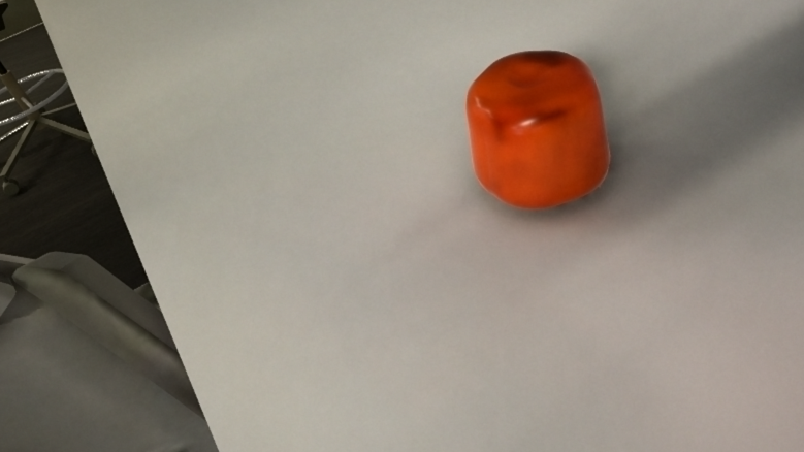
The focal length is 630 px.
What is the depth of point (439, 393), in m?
0.192
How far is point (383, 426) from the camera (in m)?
0.189
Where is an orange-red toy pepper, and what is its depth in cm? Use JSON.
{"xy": [555, 139], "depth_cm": 21.9}
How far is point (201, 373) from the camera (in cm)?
22.5
